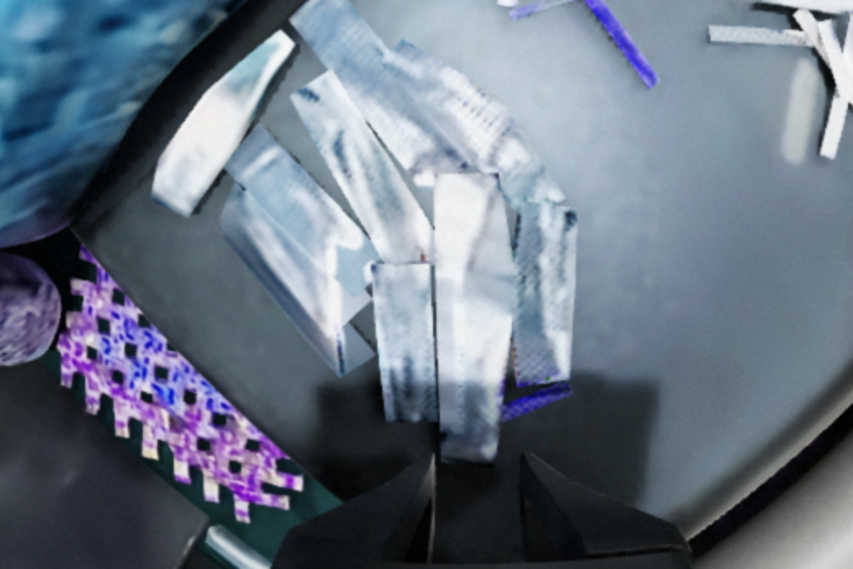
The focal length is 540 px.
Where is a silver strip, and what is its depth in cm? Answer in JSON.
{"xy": [469, 202], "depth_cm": 13.7}
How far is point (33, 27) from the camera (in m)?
0.061
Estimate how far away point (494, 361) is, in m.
0.150
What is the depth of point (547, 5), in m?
0.127
